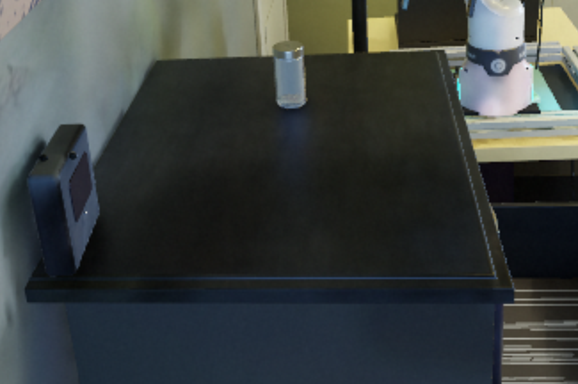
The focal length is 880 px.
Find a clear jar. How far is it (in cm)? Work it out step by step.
Pixel: (287, 95)
Endpoints: (288, 60), (292, 108)
Span in pixels = sqrt((292 - 288)^2 + (108 - 60)^2) = 48 px
Physical span: about 7.2 cm
Depth = focal length * physical span / span in pixels = 880 * 7.2 / 48 = 132.0 cm
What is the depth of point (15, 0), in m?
0.823
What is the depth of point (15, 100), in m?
0.913
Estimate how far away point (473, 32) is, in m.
1.788
